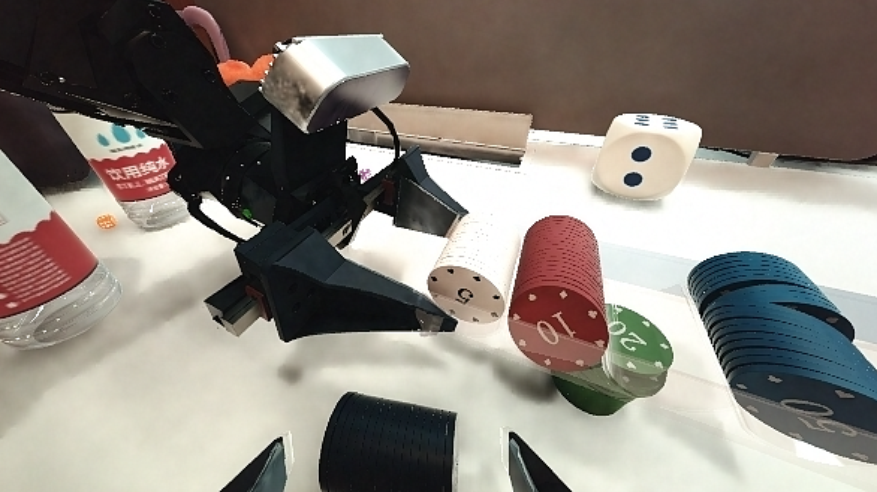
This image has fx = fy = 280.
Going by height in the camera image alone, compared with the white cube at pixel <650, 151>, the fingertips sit lower.
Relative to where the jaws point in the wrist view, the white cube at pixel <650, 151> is 0.112 m up.
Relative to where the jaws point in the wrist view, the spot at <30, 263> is 0.032 m up.
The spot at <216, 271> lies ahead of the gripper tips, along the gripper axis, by 0.171 m.
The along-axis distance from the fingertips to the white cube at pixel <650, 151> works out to 0.232 m.
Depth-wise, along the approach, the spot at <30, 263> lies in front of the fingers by 0.092 m.
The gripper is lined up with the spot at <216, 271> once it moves 0.173 m left and 0.001 m up.
